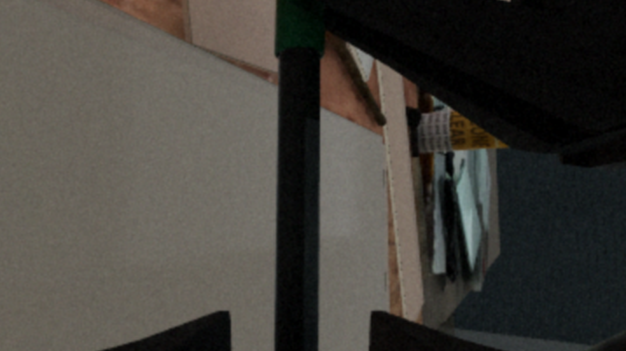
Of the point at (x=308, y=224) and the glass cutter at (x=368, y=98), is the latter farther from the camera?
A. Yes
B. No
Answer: A
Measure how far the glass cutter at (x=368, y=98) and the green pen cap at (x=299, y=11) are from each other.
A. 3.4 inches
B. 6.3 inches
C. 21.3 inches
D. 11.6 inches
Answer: D
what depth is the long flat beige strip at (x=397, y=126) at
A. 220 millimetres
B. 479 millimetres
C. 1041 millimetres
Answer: B
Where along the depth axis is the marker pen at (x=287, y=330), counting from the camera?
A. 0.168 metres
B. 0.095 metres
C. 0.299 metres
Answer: B
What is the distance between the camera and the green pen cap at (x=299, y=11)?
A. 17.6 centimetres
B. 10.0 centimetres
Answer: B
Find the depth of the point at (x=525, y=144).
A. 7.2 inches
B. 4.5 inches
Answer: B
